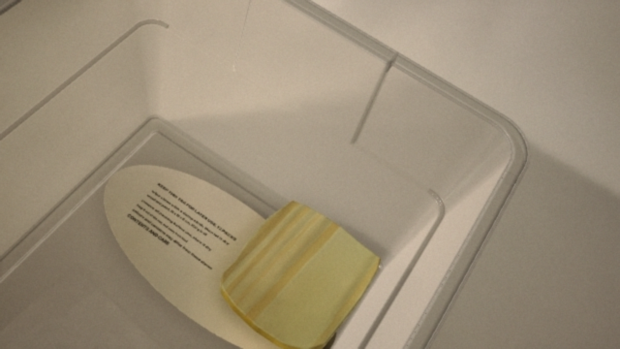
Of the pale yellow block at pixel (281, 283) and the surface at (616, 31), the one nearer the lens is the pale yellow block at pixel (281, 283).
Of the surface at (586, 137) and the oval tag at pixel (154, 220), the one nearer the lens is the oval tag at pixel (154, 220).
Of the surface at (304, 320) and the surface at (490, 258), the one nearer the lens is the surface at (304, 320).
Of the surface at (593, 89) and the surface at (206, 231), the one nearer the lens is the surface at (206, 231).
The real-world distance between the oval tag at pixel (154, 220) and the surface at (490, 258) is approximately 0.18 metres.
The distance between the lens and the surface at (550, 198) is 0.40 metres.
